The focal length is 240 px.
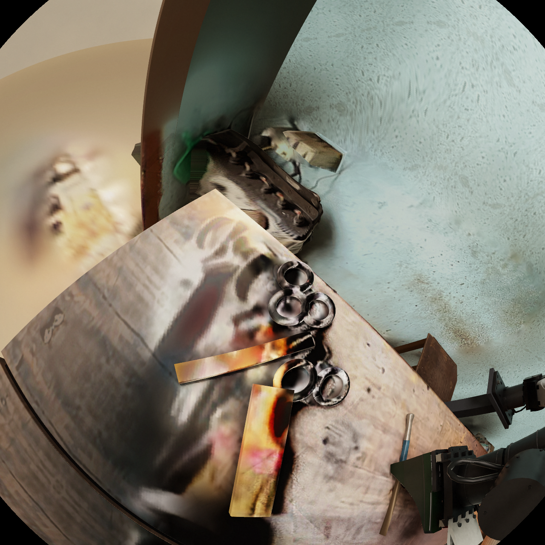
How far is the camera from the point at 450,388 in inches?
30.91

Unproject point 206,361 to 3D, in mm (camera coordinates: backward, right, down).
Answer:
(-212, -62, 84)

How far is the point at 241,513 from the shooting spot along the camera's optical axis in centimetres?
14.5

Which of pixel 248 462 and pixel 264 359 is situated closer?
pixel 248 462

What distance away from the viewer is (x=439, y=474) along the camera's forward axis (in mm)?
148

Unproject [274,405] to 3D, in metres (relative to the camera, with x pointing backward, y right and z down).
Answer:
(-0.201, 0.002, 0.123)

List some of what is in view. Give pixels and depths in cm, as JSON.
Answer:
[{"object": "flat yellow block", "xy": [261, 432], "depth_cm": 18.7}]

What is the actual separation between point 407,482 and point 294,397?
0.628 ft

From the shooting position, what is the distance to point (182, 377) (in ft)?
0.643

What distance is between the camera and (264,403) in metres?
0.199

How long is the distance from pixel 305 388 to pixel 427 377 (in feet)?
2.746

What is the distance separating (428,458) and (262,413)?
0.195 meters

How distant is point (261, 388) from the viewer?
0.204 metres

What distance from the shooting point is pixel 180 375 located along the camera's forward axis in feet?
0.644

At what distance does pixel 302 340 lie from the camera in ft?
0.846

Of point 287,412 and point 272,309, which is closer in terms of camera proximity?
point 287,412

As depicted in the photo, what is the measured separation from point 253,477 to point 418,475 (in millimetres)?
185

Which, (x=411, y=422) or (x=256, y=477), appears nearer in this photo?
(x=256, y=477)
